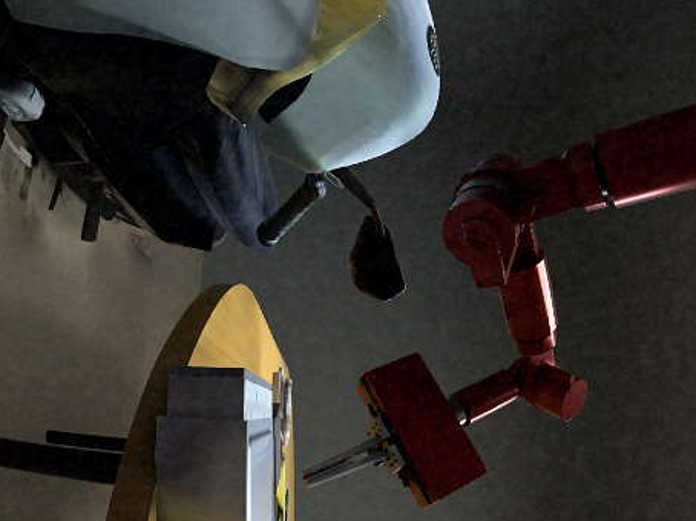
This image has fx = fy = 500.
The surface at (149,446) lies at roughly 23 cm from the camera.
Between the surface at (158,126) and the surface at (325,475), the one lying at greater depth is the surface at (158,126).
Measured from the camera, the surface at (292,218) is 69 cm away.
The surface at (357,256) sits 69 cm from the camera.
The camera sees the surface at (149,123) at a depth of 78 cm.
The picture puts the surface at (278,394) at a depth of 82 cm.
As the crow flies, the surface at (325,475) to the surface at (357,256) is 32 cm.
